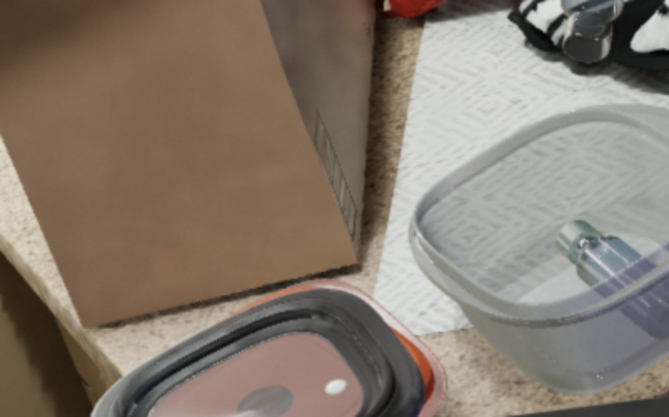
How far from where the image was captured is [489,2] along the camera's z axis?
2.33 meters

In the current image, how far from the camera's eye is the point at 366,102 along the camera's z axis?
7.374ft

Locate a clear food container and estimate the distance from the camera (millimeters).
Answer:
(543,316), 1889 millimeters

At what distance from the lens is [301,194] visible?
2.08 meters

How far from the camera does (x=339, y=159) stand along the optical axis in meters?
2.13

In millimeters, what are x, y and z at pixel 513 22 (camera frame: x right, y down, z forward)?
(114, -119, 2247)

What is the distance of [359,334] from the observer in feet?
6.39

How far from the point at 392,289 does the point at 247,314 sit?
0.13 m

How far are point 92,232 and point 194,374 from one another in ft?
0.54

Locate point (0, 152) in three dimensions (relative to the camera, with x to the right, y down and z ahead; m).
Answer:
(-0.223, -0.037, 2.357)

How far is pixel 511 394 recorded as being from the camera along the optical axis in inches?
77.63

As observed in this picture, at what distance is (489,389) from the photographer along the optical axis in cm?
198.1

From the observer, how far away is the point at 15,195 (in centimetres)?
230.6
